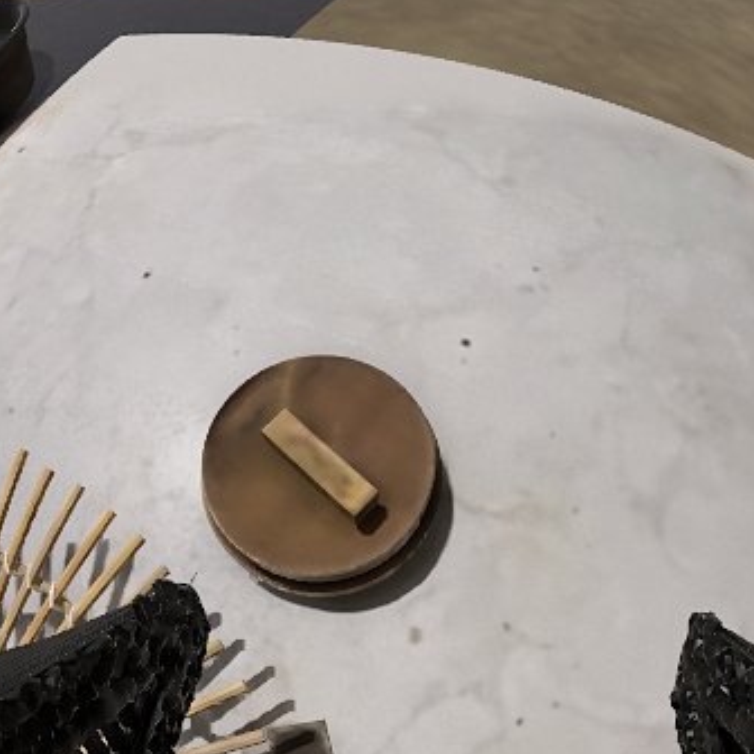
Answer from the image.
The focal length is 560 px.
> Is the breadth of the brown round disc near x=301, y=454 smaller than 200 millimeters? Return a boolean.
true
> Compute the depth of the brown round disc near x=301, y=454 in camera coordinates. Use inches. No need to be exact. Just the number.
9
